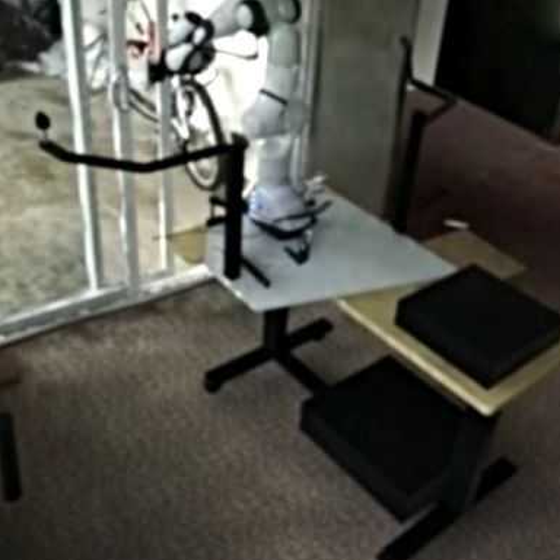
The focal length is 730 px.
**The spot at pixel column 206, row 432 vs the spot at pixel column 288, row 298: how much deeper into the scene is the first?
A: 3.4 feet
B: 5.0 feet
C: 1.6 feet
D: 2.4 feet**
C

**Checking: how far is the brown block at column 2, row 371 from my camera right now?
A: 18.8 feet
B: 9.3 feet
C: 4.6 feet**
B

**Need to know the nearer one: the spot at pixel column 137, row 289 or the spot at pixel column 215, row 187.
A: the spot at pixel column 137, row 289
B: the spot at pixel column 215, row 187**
A

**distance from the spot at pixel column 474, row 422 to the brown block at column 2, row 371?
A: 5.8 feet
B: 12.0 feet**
A

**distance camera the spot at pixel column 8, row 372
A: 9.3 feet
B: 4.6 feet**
A

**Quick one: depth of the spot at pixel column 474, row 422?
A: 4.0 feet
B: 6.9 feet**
B

